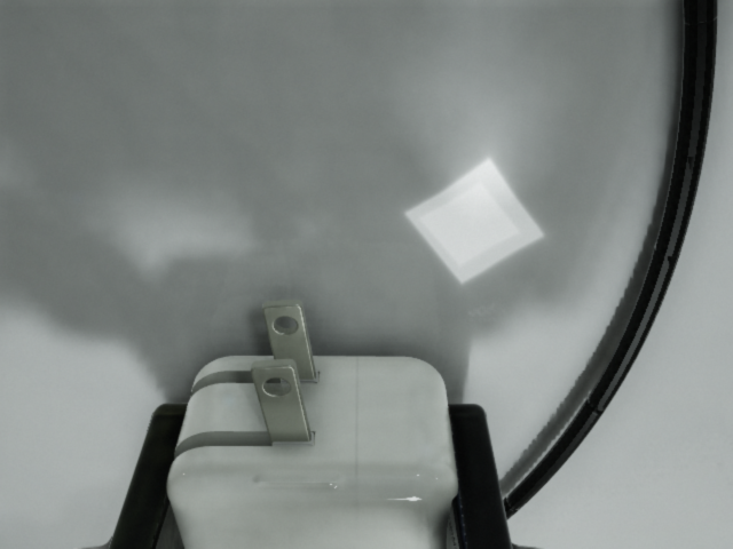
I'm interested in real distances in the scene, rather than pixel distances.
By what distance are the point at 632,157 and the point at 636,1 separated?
0.074ft

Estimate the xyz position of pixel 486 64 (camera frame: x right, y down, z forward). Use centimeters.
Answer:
(1.6, -2.8, 8.8)

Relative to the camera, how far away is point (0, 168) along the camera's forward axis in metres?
0.097

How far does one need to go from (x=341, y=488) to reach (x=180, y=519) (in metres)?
0.026

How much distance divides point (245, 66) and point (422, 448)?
0.060 meters

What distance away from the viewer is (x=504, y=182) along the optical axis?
0.099 m

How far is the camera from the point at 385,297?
0.370 feet

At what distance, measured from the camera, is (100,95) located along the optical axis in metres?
0.090

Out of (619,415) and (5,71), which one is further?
(619,415)

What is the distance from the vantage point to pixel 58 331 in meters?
0.118

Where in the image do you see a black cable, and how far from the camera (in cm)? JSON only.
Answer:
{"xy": [703, 45], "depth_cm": 8.2}

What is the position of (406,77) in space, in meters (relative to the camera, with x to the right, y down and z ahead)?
(0.005, -0.027, 0.089)

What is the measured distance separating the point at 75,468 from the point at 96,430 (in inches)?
0.60

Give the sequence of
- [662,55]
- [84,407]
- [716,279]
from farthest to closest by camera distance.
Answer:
[84,407] → [716,279] → [662,55]

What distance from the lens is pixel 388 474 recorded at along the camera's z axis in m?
0.094

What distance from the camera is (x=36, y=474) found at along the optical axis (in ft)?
0.472

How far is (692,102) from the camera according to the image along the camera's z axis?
0.284 feet

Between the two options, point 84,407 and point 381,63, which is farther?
point 84,407
